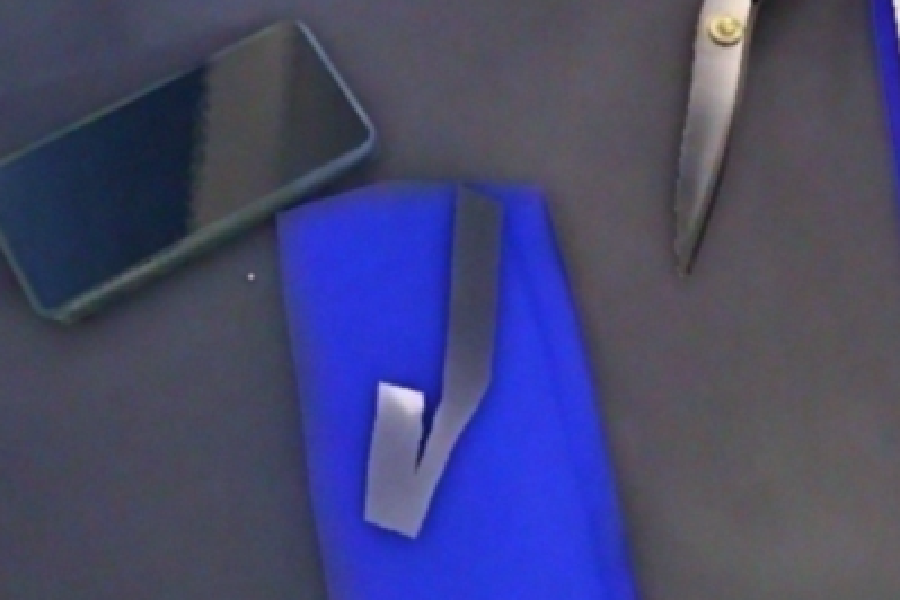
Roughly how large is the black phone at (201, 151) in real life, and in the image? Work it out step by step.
True span ~ 16.0 cm
Edges: (6, 256), (340, 78)
Span in pixels = sqrt((340 - 6)**2 + (256 - 78)**2) = 378 px
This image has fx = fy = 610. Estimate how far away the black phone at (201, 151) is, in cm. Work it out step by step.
Depth = focal length * true span / span in pixels = 610 * 16.0 / 378 = 25.8 cm
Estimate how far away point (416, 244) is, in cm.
26.6
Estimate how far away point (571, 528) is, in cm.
24.4
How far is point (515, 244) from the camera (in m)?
0.267
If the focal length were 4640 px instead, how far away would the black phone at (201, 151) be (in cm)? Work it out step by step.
Depth = focal length * true span / span in pixels = 4640 * 16.0 / 378 = 196.4 cm
